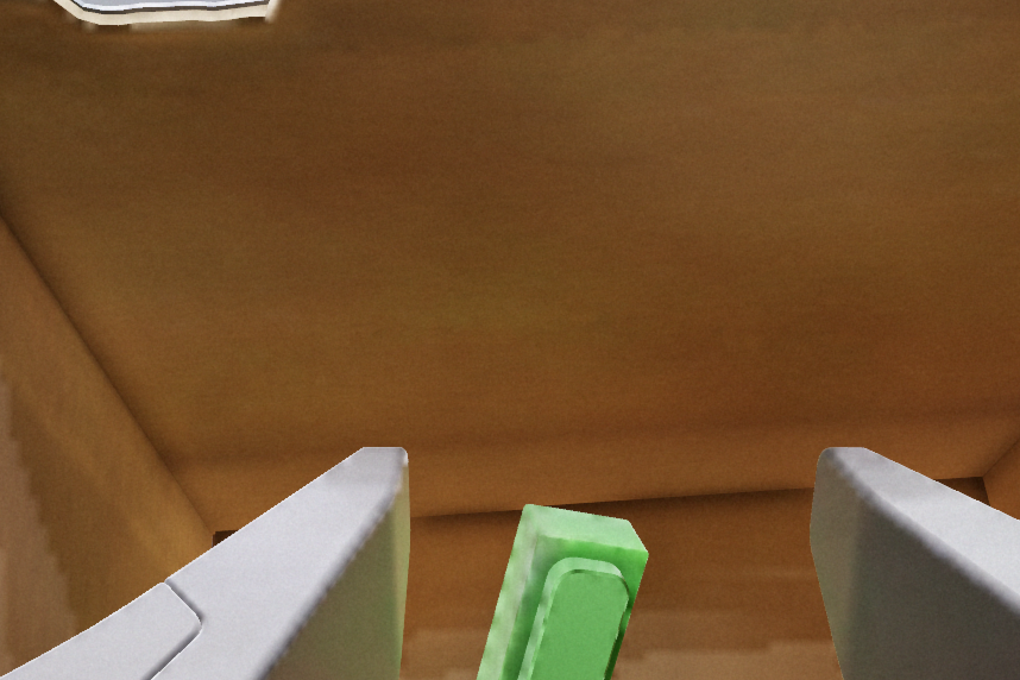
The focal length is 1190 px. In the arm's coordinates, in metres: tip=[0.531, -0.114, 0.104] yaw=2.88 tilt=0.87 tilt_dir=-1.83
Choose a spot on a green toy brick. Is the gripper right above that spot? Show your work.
Green toy brick: at (580, 565)
Going straight down, the gripper lands at: (581, 640)
Offset right in the picture ≈ 0.000 m
Offset up in the picture ≈ 0.008 m
Picture right, in the arm's axes = (cos(yaw), sin(yaw)) = (cos(2.88), sin(2.88)) = (-0.966, 0.259)
Picture up, in the arm's axes = (-sin(yaw), cos(yaw)) = (-0.259, -0.966)
Move = offset right × picture right + offset up × picture up = 0.000 × (-0.966, 0.259) + 0.008 × (-0.259, -0.966) = (-0.002, -0.008) m
Target = tip + move = (0.531, -0.114) + (-0.002, -0.008) = (0.529, -0.122) m
Distance to move = √((-0.002)² + (-0.008)²) = 0.008 m
Lined up (within 0.02 m)? 0.008 < 0.02, so yes
